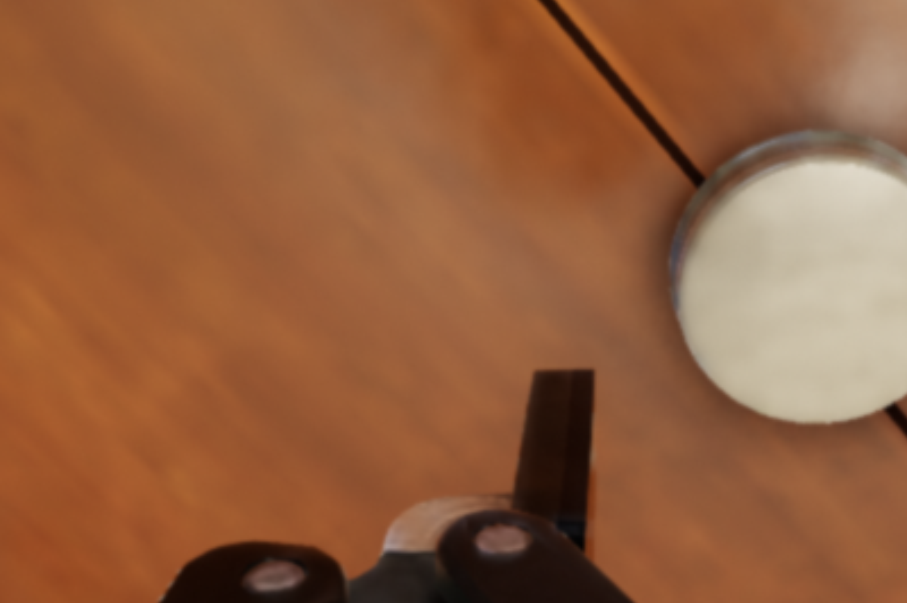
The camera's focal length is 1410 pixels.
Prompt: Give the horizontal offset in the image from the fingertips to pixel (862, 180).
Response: right: 7 millimeters

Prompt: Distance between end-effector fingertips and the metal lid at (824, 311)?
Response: 41 millimeters

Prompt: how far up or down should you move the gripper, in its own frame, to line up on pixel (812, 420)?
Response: down: 18 millimeters

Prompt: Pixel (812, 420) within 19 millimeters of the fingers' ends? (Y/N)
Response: N

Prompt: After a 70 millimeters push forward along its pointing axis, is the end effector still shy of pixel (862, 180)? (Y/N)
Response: N

